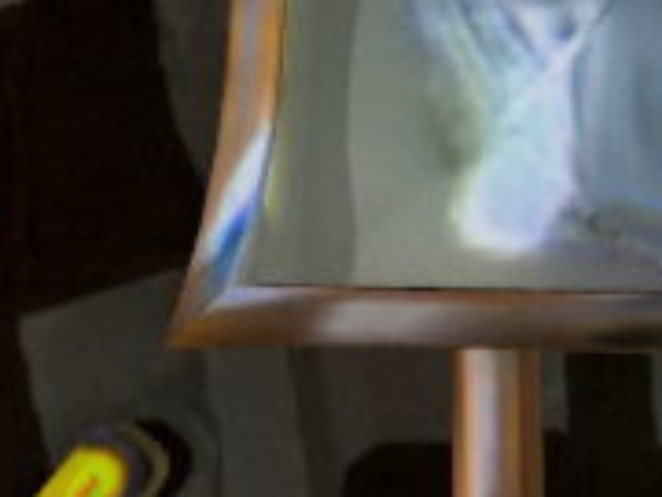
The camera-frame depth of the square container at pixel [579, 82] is 18.1 cm.
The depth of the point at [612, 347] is 14.6 cm.
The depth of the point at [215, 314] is 15.0 cm.
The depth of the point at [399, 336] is 15.5 cm.
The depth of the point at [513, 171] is 18.5 cm.
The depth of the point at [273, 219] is 16.5 cm.
